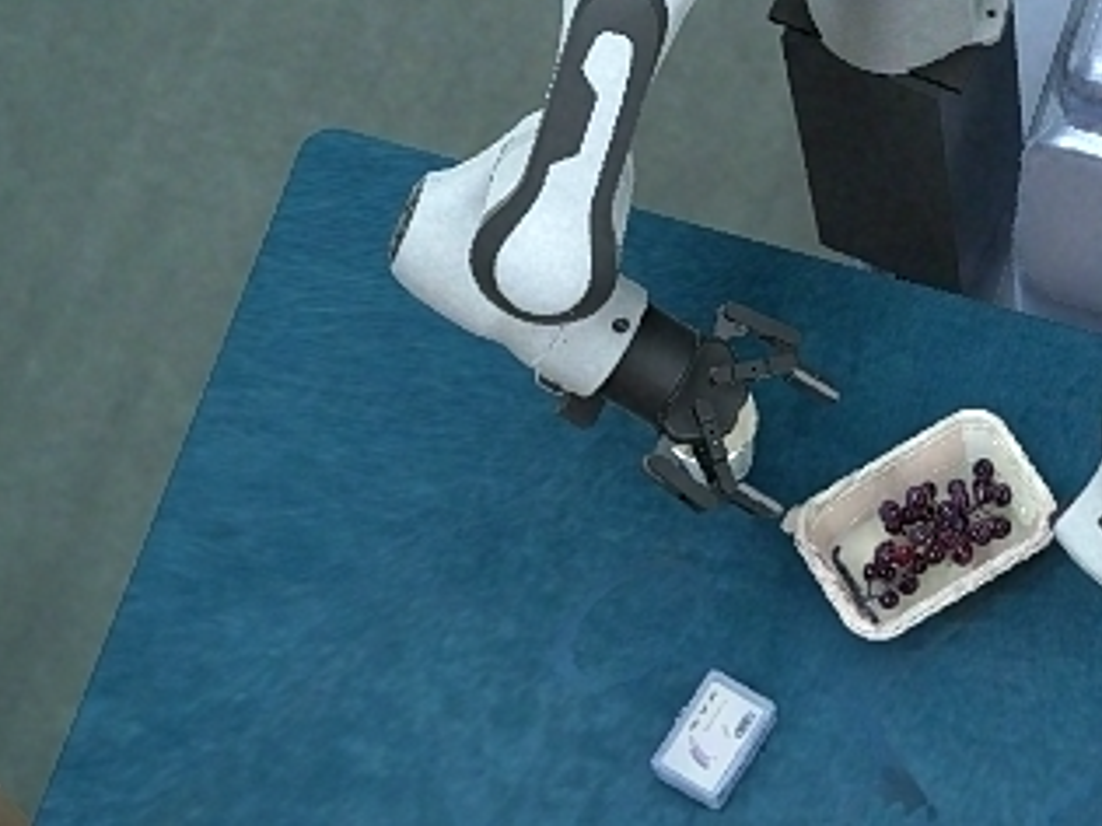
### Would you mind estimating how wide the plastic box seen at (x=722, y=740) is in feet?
0.2 feet

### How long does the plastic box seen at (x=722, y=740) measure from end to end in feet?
0.3 feet

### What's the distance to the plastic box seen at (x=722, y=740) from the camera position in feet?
10.7 feet

